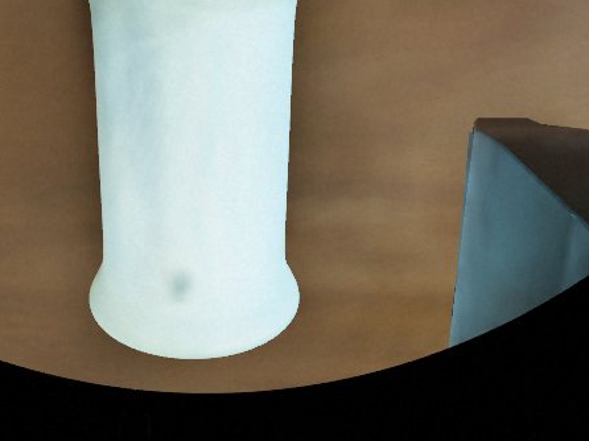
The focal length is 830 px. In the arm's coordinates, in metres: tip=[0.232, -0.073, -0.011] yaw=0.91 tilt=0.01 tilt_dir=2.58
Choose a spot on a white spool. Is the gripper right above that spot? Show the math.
White spool: at (197, 244)
Going straight down, the gripper lands at: (194, 159)
Gap right in the image ~ 0.000 m
Gap up in the image ~ -0.011 m
Image right, in the arm's axes = (cos(yaw), sin(yaw)) = (cos(0.91), sin(0.91)) = (0.614, 0.790)
Image up, in the arm's axes = (-sin(yaw), cos(yaw)) = (-0.790, 0.614)
Move = gap right * image right + gap up * image up = 0.000 * (0.614, 0.790) + (-0.011) * (-0.790, 0.614) = (0.009, -0.007) m
Goal = tip + move = (0.232, -0.073) + (0.009, -0.007) = (0.241, -0.080) m
Distance to move = sqrt(0.009**2 + (-0.007)**2) = 0.011 m
Lined up (within 0.02 m)? 0.011 < 0.02, so yes
